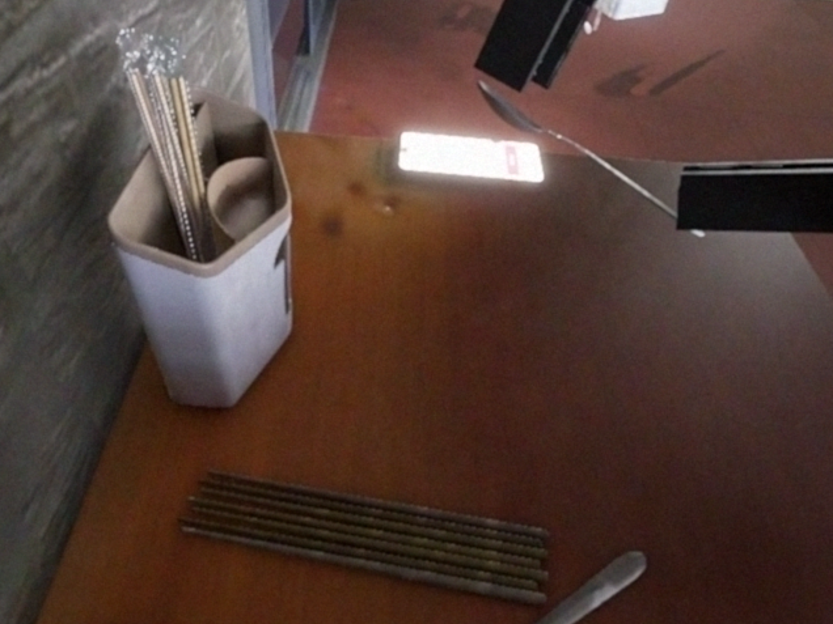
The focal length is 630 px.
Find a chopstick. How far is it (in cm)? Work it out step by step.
Pixel: (396, 548)
Endpoints: (191, 508), (547, 577)
Size in pixels = sqrt((547 - 191)**2 + (577 - 508)**2) = 363 px
Physical size ~ 22.3 cm
Distance = focal length * physical size / size in pixels = 630 * 22.3 / 363 = 38.7 cm
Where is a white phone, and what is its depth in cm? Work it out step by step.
Pixel: (435, 151)
Endpoints: (397, 153), (543, 167)
Size in pixels = sqrt((543 - 397)**2 + (167 - 153)**2) = 147 px
Physical size ~ 15.8 cm
Distance = focal length * physical size / size in pixels = 630 * 15.8 / 147 = 67.7 cm
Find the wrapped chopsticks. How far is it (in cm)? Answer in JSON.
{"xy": [132, 75], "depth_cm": 36.3}
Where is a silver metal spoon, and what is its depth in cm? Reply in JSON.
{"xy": [512, 117], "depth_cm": 34.5}
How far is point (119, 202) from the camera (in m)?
0.35
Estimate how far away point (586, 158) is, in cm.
71.1
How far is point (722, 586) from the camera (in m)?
0.39
